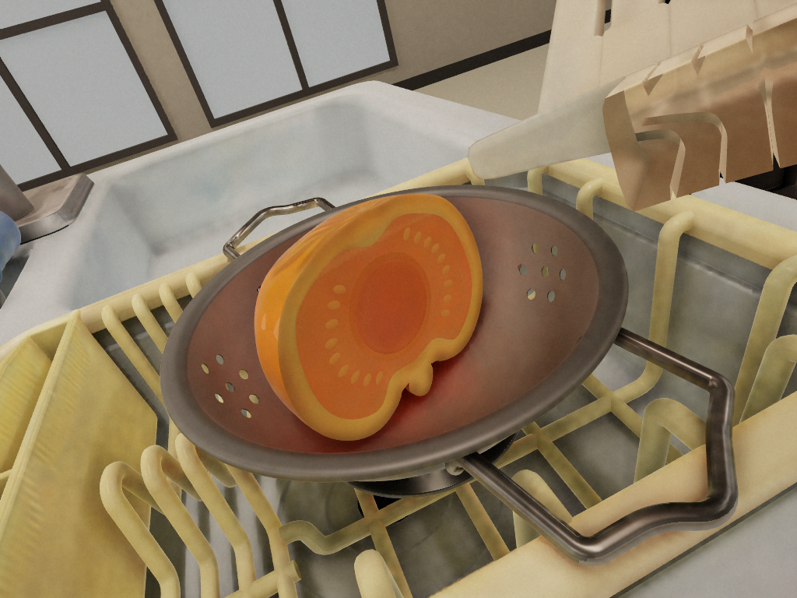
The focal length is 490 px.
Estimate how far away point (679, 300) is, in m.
0.126
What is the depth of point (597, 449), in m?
0.136
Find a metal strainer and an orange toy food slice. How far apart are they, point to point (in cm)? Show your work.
Metal strainer: at (538, 353), depth: about 11.4 cm
Orange toy food slice: at (413, 283), depth: about 11.3 cm
Offset across the image: about 3.4 cm
Depth offset = 11.4 - 11.3 = 0.1 cm
Straight-line distance = sqrt(offset across the image^2 + depth offset^2) = sqrt(3.4^2 + 0.1^2) = 3.4 cm
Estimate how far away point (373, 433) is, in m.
0.110
